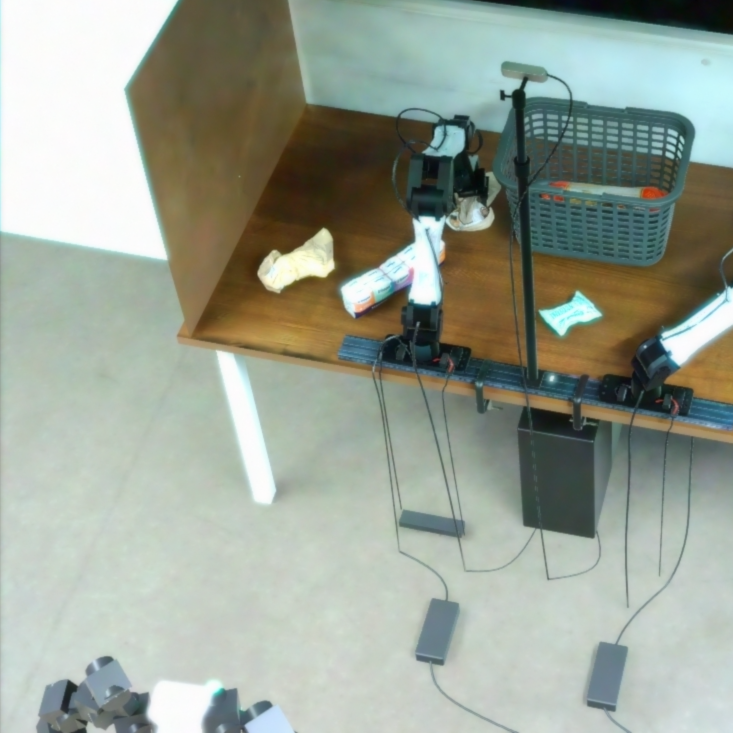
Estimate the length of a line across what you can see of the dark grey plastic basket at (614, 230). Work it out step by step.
Actual size ≈ 36.1 cm
Edges: (598, 260), (619, 108)
Size in the image = √((619 − 598)² + (260 − 108)²) = 153 px
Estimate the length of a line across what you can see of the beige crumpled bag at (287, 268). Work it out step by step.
Actual size ≈ 18.5 cm
Edges: (261, 280), (332, 248)
Size in the image = √((332 − 261)² + (280 − 248)²) = 78 px
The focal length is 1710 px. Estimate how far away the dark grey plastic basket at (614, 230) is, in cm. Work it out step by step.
Depth = focal length × actual size / size in the image = 1710 × 36.1 / 153 = 403.5 cm
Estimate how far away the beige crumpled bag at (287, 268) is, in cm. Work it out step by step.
Depth = focal length × actual size / size in the image = 1710 × 18.5 / 78 = 405.6 cm
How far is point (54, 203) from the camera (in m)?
5.061
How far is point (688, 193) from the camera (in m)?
4.192
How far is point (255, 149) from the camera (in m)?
4.162
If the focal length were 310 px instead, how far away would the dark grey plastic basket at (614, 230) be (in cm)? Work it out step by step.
Depth = focal length × actual size / size in the image = 310 × 36.1 / 153 = 73.1 cm
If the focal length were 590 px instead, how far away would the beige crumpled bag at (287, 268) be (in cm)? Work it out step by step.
Depth = focal length × actual size / size in the image = 590 × 18.5 / 78 = 139.9 cm
